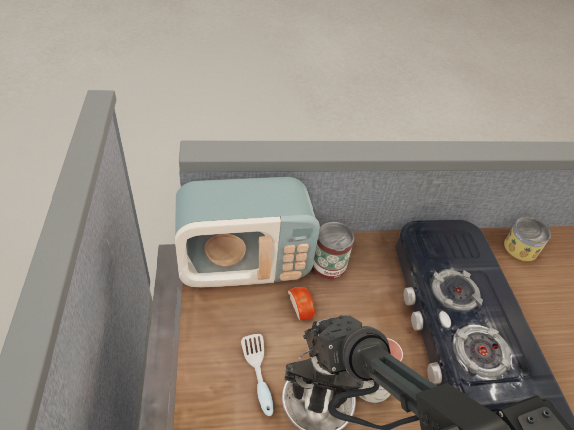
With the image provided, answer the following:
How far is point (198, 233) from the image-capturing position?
2.350 feet

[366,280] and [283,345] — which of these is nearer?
[283,345]

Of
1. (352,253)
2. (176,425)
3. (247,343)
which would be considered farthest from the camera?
(352,253)

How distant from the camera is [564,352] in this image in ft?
2.576

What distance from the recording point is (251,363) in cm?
72.8

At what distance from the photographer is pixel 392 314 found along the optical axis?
2.654ft

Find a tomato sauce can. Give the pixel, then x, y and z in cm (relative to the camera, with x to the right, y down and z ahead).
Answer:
[325,261], at (6.4, 7.8, 82.0)

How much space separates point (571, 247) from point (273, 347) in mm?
619

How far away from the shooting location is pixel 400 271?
87.2 cm

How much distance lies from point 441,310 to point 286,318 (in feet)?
0.804

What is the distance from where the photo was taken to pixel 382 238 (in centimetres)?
92.4

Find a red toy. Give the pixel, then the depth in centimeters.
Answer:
(300,300), 77.9 centimeters

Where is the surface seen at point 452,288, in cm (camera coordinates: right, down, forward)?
(26.8, 12.0, 79.5)

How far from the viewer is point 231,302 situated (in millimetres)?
802

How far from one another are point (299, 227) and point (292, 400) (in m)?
0.245

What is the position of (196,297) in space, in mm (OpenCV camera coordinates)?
(-146, 135, 804)

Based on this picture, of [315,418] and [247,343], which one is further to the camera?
[247,343]

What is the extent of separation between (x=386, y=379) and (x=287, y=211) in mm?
356

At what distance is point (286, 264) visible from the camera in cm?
79.8
